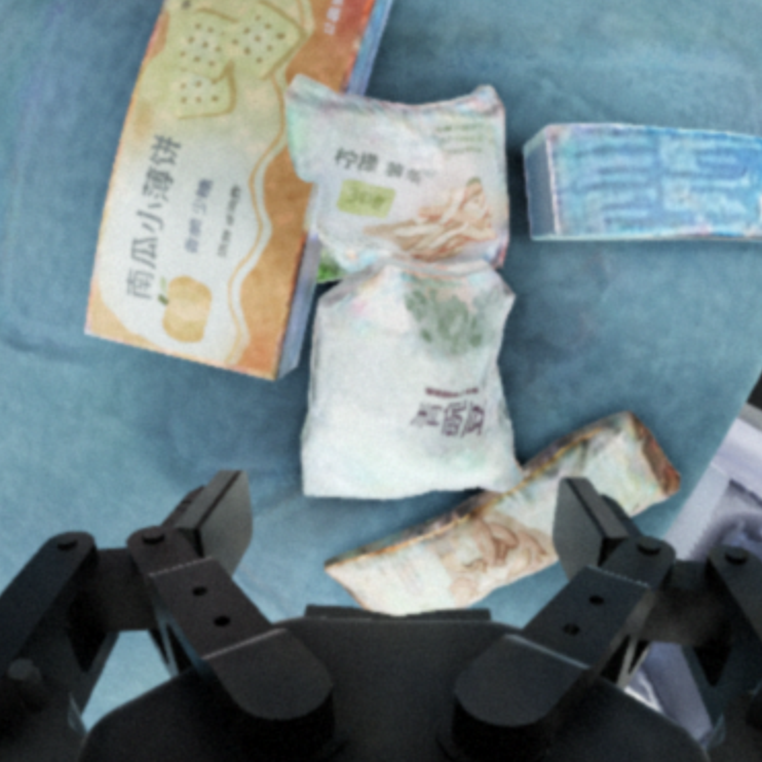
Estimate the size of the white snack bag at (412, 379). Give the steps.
Physical size ~ 10.9 cm
Opposite edges: (412, 262), (412, 494)
Size in the image = 494 - 262 = 232 px
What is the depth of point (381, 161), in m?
0.205
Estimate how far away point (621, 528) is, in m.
0.113
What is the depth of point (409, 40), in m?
0.231
